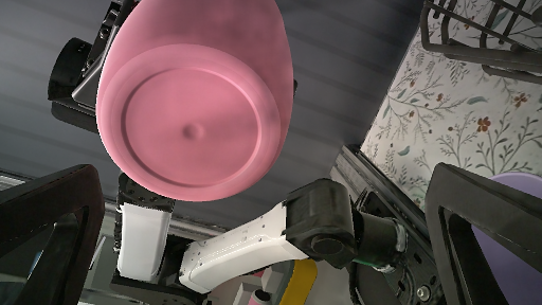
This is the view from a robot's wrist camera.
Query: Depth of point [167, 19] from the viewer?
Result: 10.7 cm.
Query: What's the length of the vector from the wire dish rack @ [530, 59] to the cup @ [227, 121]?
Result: 17.5 cm.
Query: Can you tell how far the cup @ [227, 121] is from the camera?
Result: 11.3 cm.
